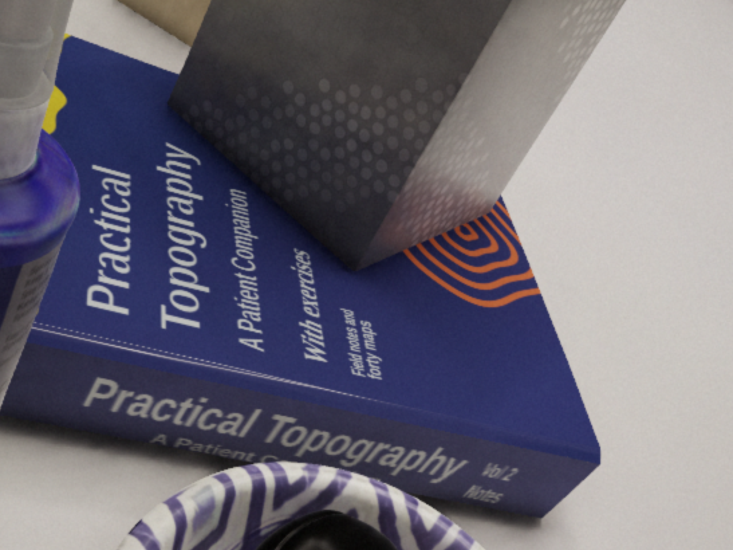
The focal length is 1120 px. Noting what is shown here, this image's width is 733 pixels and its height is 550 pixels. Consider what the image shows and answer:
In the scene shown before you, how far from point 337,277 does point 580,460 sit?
116 mm

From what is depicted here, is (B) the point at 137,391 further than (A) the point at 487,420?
No

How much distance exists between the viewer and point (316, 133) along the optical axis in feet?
1.412

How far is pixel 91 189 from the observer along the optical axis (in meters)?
0.407

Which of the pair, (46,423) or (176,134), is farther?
(176,134)

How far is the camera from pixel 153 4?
2.006 feet

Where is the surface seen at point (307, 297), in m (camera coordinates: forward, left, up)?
(0.416, 0.022, -0.008)

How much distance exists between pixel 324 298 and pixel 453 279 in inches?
2.82

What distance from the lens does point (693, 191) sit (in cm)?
78.9

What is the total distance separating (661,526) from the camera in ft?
1.584

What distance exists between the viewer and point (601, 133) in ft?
2.602

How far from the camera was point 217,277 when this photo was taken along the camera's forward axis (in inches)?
15.79

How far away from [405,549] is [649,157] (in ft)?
1.656

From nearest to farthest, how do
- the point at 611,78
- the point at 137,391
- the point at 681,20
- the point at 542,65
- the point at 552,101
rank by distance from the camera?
the point at 137,391
the point at 542,65
the point at 552,101
the point at 611,78
the point at 681,20

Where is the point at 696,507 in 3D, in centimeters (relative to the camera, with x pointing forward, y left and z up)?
(50.5, -14.8, -10.4)

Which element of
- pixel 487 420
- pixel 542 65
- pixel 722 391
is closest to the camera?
pixel 487 420

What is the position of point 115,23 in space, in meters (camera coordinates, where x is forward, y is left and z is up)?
(0.600, 0.135, 0.135)

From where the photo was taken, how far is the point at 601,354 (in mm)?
567

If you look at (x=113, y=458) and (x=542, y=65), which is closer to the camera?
(x=113, y=458)

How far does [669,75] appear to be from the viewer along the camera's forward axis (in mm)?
964

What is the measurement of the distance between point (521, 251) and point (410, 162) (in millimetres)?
120

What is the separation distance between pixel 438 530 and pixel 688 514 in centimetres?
18.1

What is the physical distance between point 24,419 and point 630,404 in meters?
0.298
